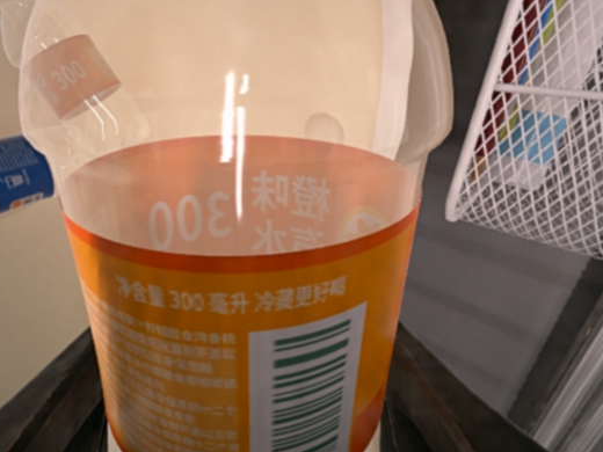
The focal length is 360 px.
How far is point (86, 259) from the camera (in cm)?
4.5
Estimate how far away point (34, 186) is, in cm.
28.8
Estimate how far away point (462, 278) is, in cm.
29.9
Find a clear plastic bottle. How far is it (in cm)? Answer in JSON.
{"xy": [183, 26], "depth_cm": 3.0}
